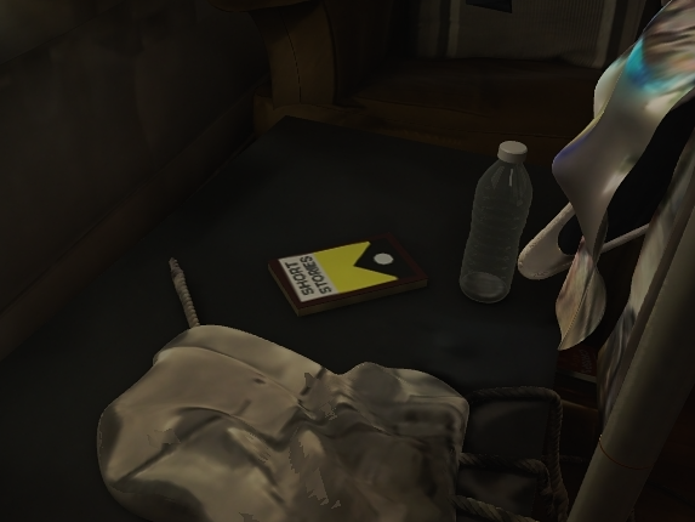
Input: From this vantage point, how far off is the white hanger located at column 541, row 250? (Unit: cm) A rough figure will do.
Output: 60 cm
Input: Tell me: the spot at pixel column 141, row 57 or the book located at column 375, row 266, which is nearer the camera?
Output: the book located at column 375, row 266
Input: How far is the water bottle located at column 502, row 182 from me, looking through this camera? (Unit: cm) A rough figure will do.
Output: 70 cm
